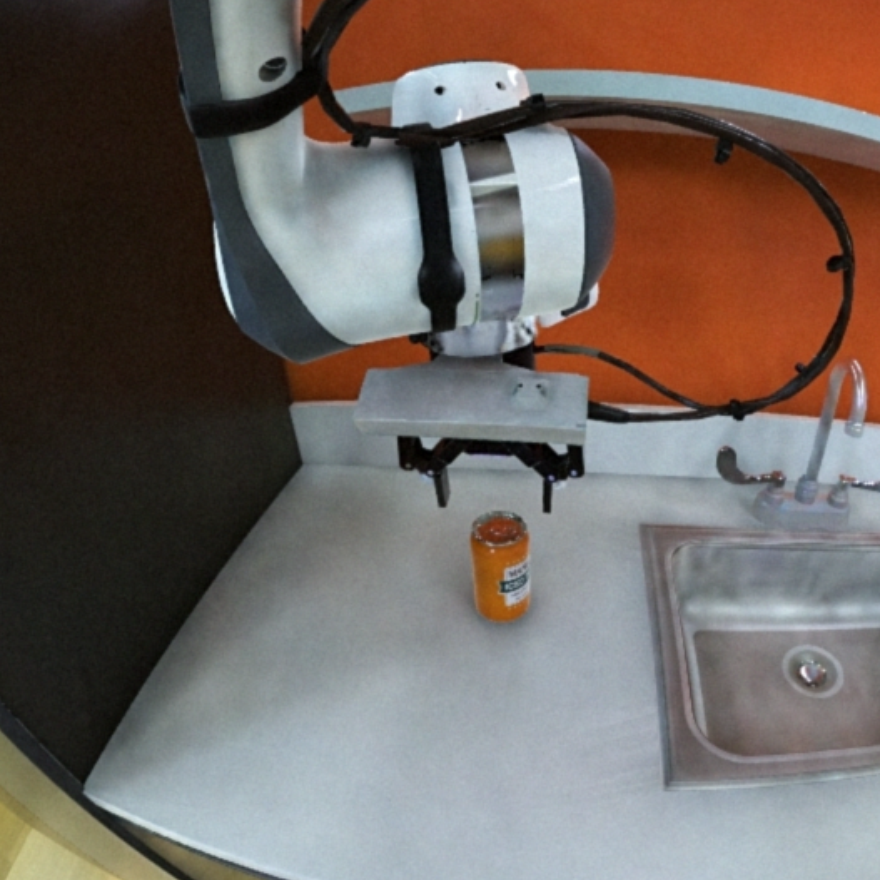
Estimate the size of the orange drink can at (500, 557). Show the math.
True span ≈ 11.3 cm
Edges: (500, 511), (500, 622)
Span in the image = 622 - 511 = 111 px
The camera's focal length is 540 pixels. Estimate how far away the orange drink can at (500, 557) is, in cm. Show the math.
Depth = focal length * true span / span in the image = 540 * 11.3 / 111 = 55.0 cm
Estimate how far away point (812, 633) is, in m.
0.640
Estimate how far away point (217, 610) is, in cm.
57.0
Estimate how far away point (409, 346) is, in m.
0.731
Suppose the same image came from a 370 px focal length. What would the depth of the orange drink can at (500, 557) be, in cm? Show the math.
Depth = focal length * true span / span in the image = 370 * 11.3 / 111 = 37.7 cm
